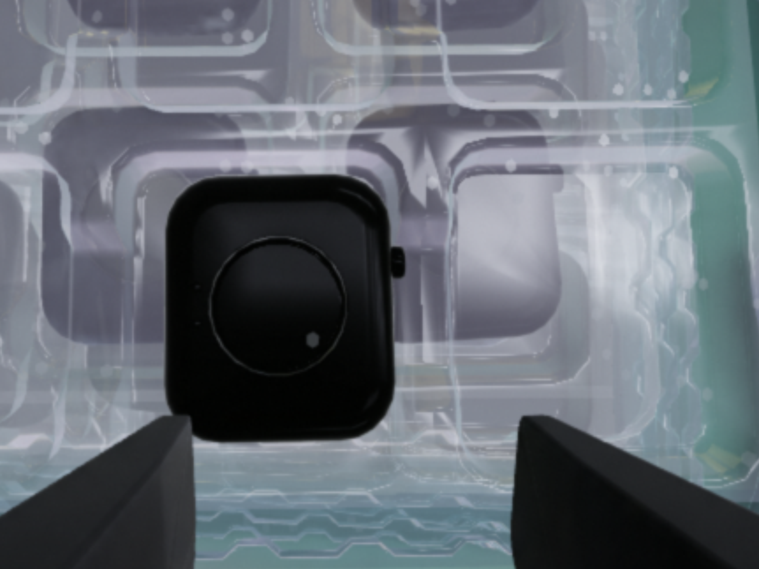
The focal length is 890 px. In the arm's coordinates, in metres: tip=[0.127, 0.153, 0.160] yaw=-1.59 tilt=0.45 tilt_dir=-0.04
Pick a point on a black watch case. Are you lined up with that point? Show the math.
Black watch case: pixel (270, 288)
Spot straight below the gripper: (331, 402)
Offset right in the image ≈ -0.009 m
Offset up in the image ≈ 0.019 m
Image right, in the arm's axes = (cos(yaw), sin(yaw)) = (cos(-1.59), sin(-1.59)) = (-0.019, -1.000)
Image up, in the arm's axes = (-sin(yaw), cos(yaw)) = (1.000, -0.019)
Move = offset right · image right + offset up · image up = -0.009 · (-0.019, -1.000) + 0.019 · (1.000, -0.019) = (0.019, 0.009) m
Goal = tip + move = (0.127, 0.153) + (0.019, 0.009) = (0.146, 0.162) m
Distance to move = √(0.019² + 0.009²) = 0.021 m
Lined up (within 0.02 m)? 0.021 ≥ 0.02, so no
